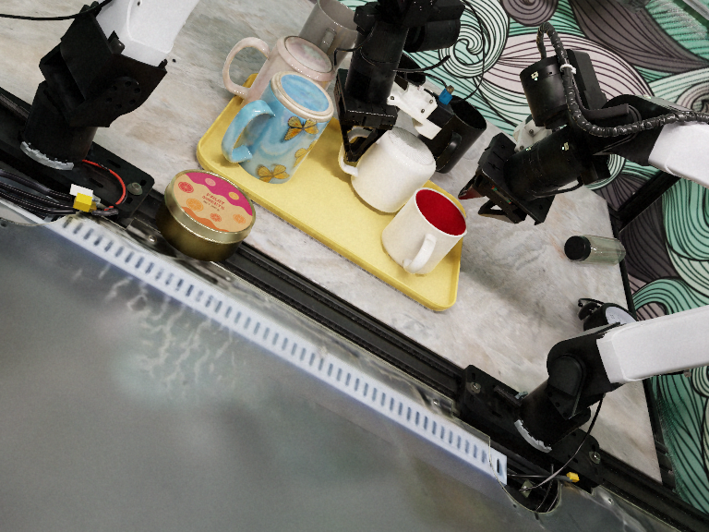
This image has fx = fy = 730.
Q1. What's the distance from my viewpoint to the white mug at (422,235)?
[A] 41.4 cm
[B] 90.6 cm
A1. B

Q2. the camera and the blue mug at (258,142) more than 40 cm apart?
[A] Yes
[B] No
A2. A

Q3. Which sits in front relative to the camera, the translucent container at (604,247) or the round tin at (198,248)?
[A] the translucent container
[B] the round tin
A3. B

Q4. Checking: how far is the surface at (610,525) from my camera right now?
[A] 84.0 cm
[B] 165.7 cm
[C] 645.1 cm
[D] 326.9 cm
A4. A

